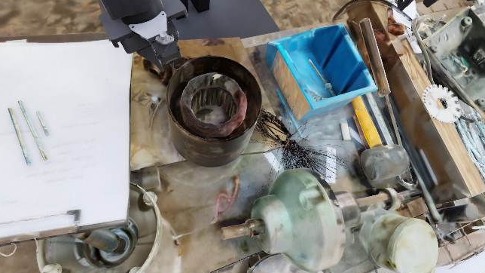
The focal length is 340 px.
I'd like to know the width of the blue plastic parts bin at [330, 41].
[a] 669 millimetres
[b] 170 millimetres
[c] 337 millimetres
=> b
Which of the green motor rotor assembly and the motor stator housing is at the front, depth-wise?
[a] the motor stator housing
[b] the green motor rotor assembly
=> b
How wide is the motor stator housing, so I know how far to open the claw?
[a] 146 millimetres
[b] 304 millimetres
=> a
